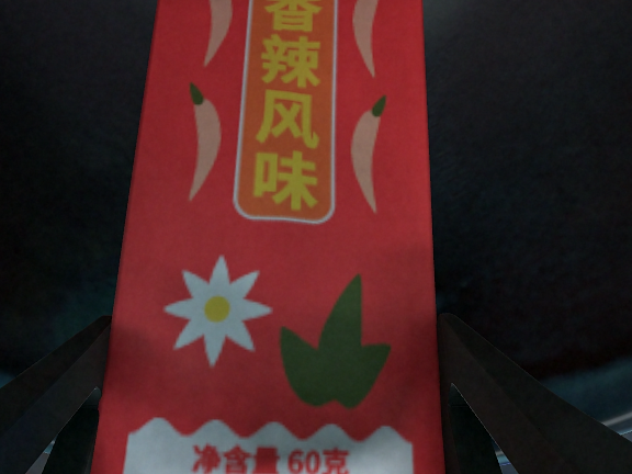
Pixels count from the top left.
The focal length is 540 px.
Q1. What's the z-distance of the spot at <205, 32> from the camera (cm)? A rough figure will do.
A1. 13 cm

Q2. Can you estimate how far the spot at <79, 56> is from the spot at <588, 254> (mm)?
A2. 205 mm

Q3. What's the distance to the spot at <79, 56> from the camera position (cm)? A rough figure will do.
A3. 22 cm

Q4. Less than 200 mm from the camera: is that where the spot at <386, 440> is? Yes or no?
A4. yes

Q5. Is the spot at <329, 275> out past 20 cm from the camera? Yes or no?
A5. no

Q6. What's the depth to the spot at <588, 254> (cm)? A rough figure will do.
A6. 16 cm

